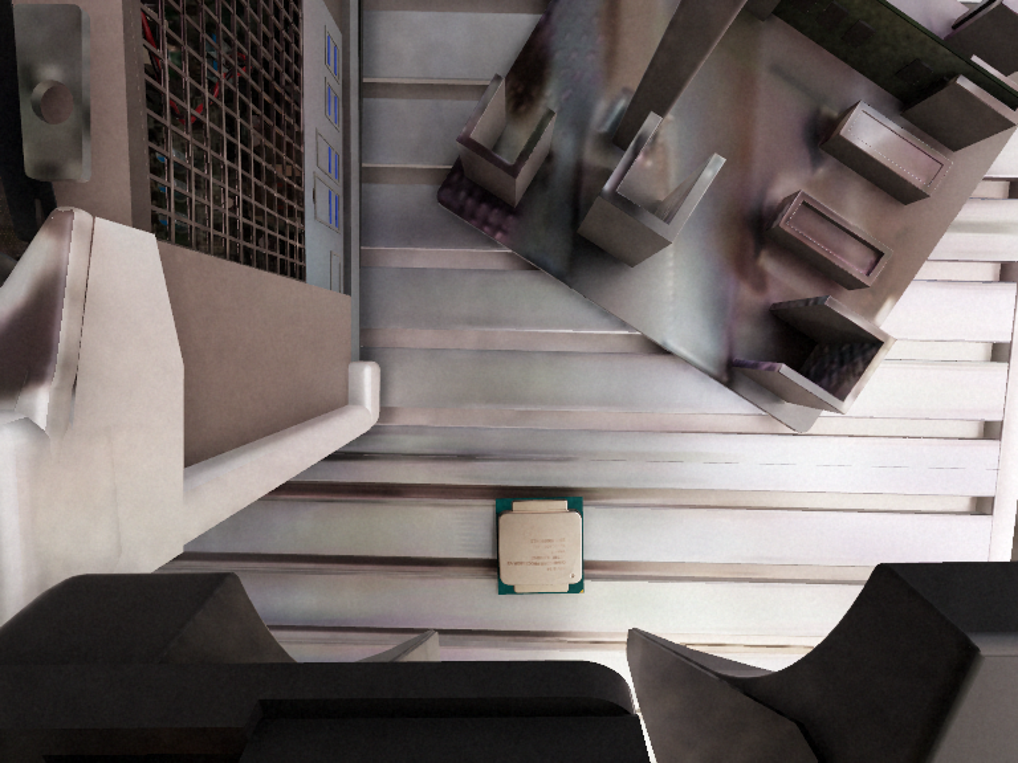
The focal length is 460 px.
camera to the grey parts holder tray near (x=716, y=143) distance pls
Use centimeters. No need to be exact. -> roughly 22 cm
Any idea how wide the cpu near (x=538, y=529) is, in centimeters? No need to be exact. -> roughly 4 cm
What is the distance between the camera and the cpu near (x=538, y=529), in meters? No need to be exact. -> roughly 0.24 m
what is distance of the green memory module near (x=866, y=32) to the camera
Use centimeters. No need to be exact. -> roughly 20 cm
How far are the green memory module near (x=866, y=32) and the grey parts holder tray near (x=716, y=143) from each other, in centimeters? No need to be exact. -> roughly 7 cm
